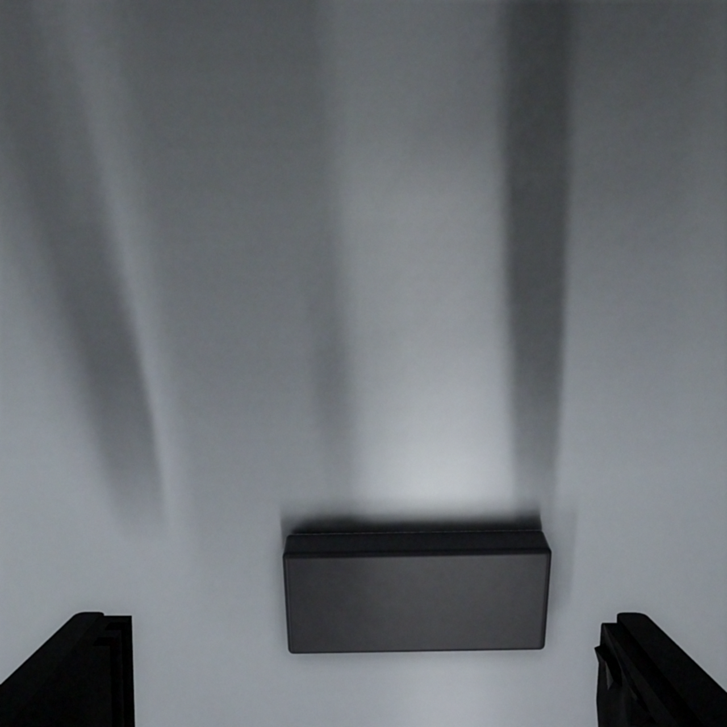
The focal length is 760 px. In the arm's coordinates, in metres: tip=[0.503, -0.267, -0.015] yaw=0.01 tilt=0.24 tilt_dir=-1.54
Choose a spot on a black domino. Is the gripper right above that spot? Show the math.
Black domino: pixel (425, 593)
Where the gripper would land: (360, 528)
Gap right in the image ~ 0.010 m
Gap up in the image ~ -0.007 m
Image right, in the arm's axes = (cos(yaw), sin(yaw)) = (cos(0.01), sin(0.01)) = (1.000, 0.010)
Image up, in the arm's axes = (-sin(yaw), cos(yaw)) = (-0.010, 1.000)
Move = gap right * image right + gap up * image up = 0.010 * (1.000, 0.010) + (-0.007) * (-0.010, 1.000) = (0.010, -0.007) m
New position = tip + move = (0.503, -0.267) + (0.010, -0.007) = (0.513, -0.274) m
Length of the move = sqrt(0.010**2 + (-0.007)**2) = 0.012 m
Lined up (within 0.02 m)? 0.012 < 0.02, so yes
